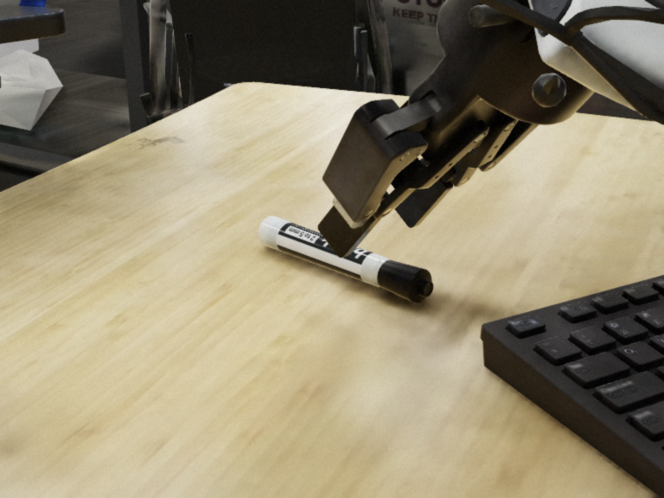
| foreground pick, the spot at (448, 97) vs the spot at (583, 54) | spot at (583, 54) |
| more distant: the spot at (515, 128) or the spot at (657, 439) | spot at (515, 128) |
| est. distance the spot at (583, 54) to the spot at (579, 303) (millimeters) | 167 |
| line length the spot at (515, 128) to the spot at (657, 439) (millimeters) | 193 |
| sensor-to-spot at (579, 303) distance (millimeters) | 443 |
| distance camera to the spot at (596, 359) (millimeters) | 401 |
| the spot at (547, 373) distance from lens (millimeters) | 397 |
